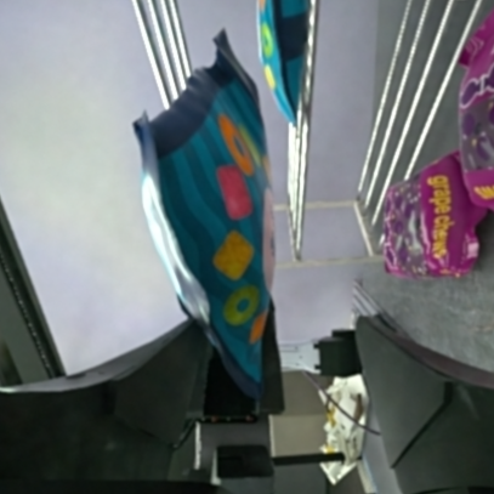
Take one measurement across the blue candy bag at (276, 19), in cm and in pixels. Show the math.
Real span ≈ 5.2 cm
Endpoints: (257, 20), (308, 19)
Apparent span = √((308 - 257)² + (20 - 19)²) = 51 px
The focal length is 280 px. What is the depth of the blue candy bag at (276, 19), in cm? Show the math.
Distance from the camera = focal length × real span / apparent span = 280 × 5.2 / 51 = 28.5 cm
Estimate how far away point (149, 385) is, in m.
0.095
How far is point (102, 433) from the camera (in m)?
0.074
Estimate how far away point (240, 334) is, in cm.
16.6
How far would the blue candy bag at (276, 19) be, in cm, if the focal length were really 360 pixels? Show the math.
Distance from the camera = focal length × real span / apparent span = 360 × 5.2 / 51 = 36.7 cm
